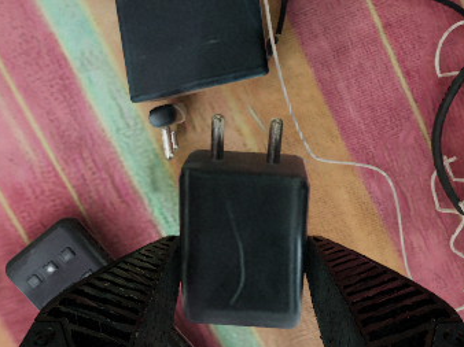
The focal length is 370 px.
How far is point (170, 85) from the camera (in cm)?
15.7
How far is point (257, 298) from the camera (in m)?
0.121
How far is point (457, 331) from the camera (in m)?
0.083
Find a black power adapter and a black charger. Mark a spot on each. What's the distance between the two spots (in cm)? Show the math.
Black power adapter: pixel (203, 19), depth ≈ 15.3 cm
Black charger: pixel (257, 274), depth ≈ 12.0 cm
Difference across the image ≈ 9.4 cm
Depth difference = 15.3 - 12.0 = 3.3 cm
Total distance = sqrt(difference across the image^2 + depth difference^2) = sqrt(9.4^2 + 3.3^2) = 10.0 cm
